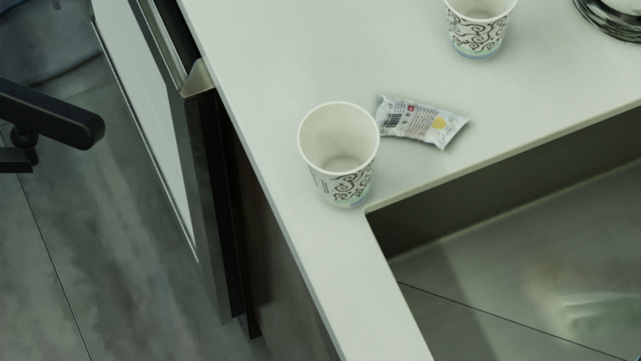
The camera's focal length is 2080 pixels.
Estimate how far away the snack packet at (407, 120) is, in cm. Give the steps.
Actual size ≈ 9.4 cm
Opposite edges: (376, 112), (455, 133)
Size in pixels = √((455 − 376)² + (133 − 112)²) = 82 px
Distance from the camera = focal length × actual size ÷ size in pixels = 2080 × 9.4 ÷ 82 = 238.4 cm
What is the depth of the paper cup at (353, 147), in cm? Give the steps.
Actual size ≈ 8.4 cm
Opposite edges: (309, 168), (380, 135)
Size in pixels = √((380 − 309)² + (168 − 135)²) = 78 px
Distance from the camera = focal length × actual size ÷ size in pixels = 2080 × 8.4 ÷ 78 = 224.0 cm
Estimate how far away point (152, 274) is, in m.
3.23
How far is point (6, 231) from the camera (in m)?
3.27
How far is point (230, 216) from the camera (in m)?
2.78
